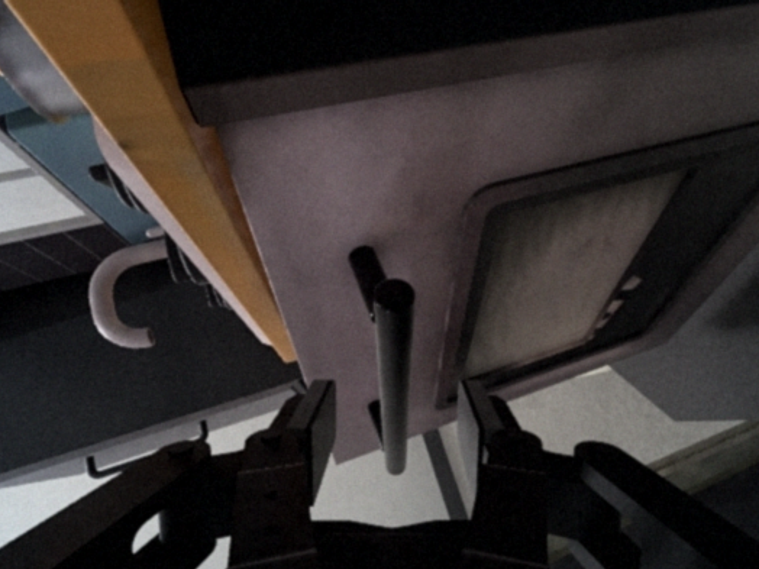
Lining up with the surface at (583, 242) — what's the left/right and up/down move for the gripper?
[A] right: 10.5 cm and up: 4.7 cm
[B] right: 10.5 cm and down: 4.7 cm
[C] left: 10.5 cm and down: 4.7 cm
[D] left: 10.5 cm and up: 4.7 cm
=> A
What's the move from fingertips to the surface at (67, 93), per gripper axis?
[A] right: 16.0 cm, down: 12.1 cm and forward: 10.0 cm
[B] right: 16.0 cm, up: 12.1 cm and forward: 10.0 cm
[C] left: 16.0 cm, down: 12.1 cm and forward: 10.0 cm
[D] left: 16.0 cm, up: 12.1 cm and forward: 10.0 cm
=> D
Going 19 cm along the direction the fingers point: short of the surface at (583, 242) still?
[A] Yes
[B] No
=> B
